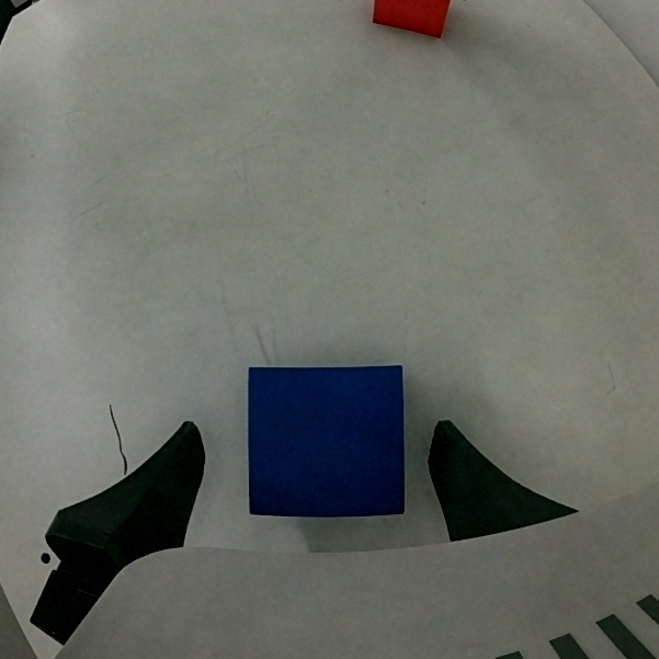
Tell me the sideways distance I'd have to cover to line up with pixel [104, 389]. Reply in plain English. Approximately 4.2 inches left.
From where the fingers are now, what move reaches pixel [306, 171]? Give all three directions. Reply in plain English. Shift 0.3 inches left, 3.6 inches up and 3.9 inches forward.
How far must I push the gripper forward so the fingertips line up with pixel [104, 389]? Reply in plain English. About 1.3 inches, forward only.
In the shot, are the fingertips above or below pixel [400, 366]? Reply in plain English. The fingertips appear below pixel [400, 366] in the shot.
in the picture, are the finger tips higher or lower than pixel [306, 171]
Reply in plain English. The finger tips are lower in the picture.
